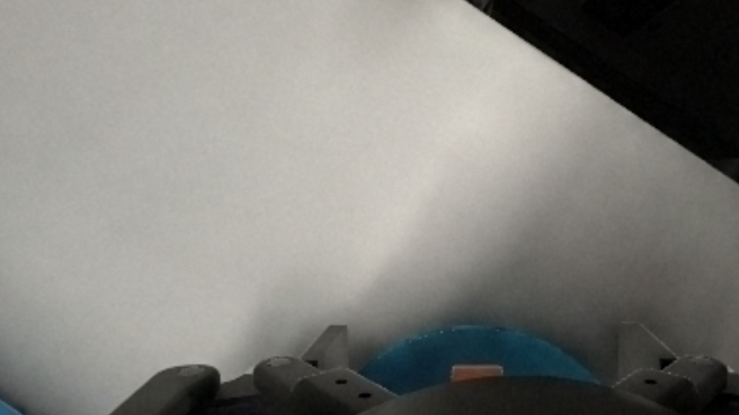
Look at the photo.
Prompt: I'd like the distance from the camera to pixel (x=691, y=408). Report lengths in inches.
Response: 4.2 in

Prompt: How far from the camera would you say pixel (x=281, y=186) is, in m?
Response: 0.190 m

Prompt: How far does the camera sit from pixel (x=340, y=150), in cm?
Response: 18.6 cm

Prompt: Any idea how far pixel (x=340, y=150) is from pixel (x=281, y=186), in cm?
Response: 2.2 cm

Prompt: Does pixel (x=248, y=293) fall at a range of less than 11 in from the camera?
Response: yes

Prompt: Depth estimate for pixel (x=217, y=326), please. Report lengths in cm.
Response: 19.7 cm

